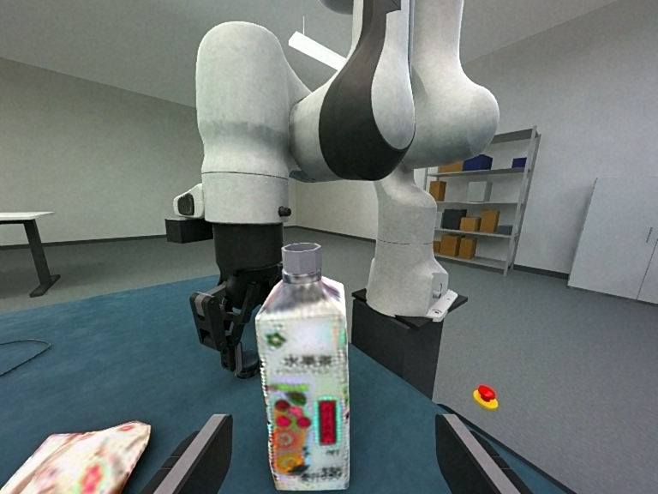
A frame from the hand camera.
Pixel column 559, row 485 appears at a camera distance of 0.602m.
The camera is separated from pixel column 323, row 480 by 0.160m.
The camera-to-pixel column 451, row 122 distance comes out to 0.303m.
